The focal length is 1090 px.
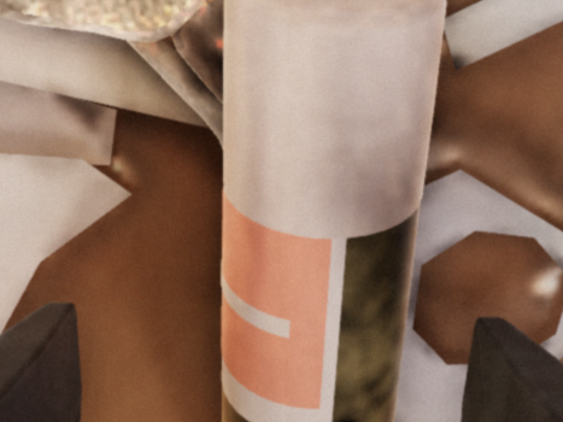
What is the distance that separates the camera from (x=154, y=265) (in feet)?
0.416

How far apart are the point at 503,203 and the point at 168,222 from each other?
0.124 ft

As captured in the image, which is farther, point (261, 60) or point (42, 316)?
point (42, 316)

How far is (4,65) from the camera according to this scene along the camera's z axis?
11.6 centimetres

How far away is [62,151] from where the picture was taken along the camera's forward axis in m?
0.121

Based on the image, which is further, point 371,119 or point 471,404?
point 471,404

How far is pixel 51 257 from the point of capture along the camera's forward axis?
0.127 m

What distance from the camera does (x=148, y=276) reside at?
127 millimetres

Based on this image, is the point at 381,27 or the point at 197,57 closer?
the point at 381,27

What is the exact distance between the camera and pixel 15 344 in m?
0.097

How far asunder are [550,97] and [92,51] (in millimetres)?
50

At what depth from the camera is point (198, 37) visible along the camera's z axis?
10.5cm

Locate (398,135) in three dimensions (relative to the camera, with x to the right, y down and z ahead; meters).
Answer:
(0.010, -0.006, 0.088)

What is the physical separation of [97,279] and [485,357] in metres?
0.047

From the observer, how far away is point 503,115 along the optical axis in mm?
120

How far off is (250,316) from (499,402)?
0.024 m

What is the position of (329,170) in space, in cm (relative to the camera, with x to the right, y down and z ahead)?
(0.4, -0.3, 8.8)

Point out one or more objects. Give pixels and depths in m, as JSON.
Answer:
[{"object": "glue stick", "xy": [288, 282], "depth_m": 0.095}]
